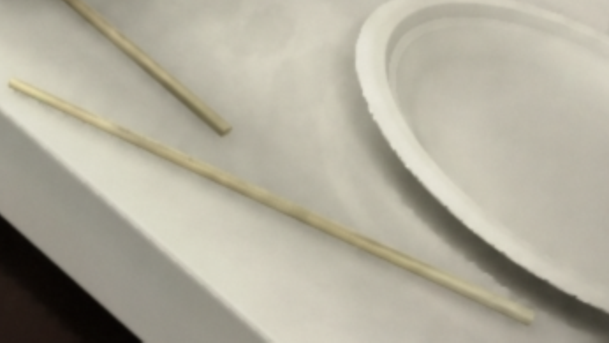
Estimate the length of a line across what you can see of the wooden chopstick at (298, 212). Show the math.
Real size ≈ 22.1 cm
Edge pixels: (8, 81), (533, 319)
Size in pixels = √((533 − 8)² + (319 − 81)²) = 576 px
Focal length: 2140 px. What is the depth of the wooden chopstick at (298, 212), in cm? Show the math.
Distance from the camera = focal length × real size / size in pixels = 2140 × 22.1 / 576 = 82.1 cm
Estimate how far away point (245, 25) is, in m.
0.93
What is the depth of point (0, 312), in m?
0.85
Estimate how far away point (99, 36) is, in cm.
87.8
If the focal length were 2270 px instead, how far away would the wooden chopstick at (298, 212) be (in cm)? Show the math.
Distance from the camera = focal length × real size / size in pixels = 2270 × 22.1 / 576 = 87.1 cm
